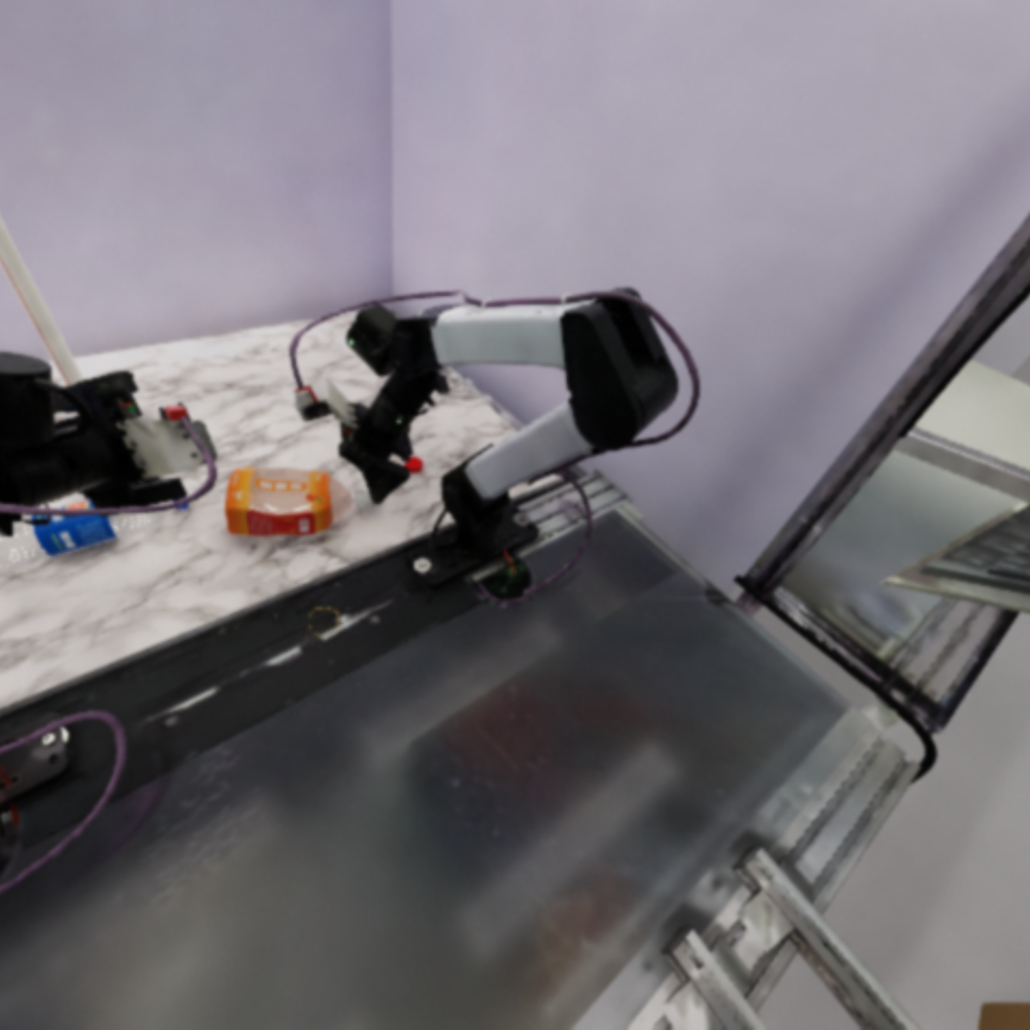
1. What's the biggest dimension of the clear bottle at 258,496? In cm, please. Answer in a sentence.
It's 17.5cm long.
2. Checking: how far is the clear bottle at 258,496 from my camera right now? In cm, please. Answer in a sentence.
Its depth is about 70.4cm.
